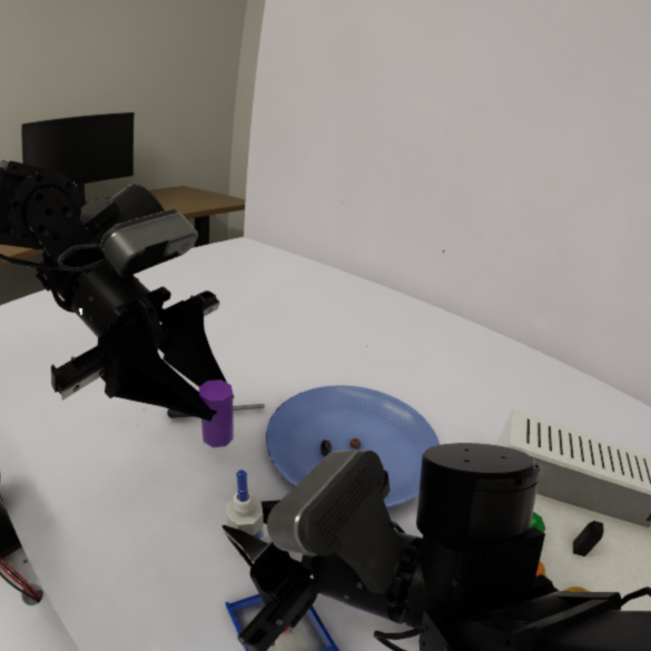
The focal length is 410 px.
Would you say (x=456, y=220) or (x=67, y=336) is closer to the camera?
(x=67, y=336)

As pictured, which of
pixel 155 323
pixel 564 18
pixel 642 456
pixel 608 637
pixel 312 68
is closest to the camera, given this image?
pixel 608 637

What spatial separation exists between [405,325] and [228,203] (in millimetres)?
1517

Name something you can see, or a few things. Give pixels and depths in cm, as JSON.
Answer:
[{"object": "container", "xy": [238, 515], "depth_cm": 27.8}, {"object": "cap", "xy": [213, 433], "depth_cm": 28.5}]

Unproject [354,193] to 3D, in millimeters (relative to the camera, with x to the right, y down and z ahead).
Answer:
(63, -297, 878)

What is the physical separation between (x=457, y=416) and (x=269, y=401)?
0.816 ft

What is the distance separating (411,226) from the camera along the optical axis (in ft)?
2.693

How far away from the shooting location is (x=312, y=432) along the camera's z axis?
45.4 cm

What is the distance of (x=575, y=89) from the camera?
528 mm

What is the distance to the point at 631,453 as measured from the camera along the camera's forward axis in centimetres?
32.2

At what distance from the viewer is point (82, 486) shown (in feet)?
1.114

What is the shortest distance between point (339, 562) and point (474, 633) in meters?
0.103

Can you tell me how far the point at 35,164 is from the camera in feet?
4.853

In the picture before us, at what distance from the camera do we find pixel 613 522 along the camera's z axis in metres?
0.302

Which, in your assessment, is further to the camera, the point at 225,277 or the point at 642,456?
the point at 225,277

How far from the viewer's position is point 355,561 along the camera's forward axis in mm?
180

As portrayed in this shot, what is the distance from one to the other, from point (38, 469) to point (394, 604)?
385 millimetres

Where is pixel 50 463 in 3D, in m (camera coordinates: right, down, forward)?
(-0.302, 0.142, 0.356)
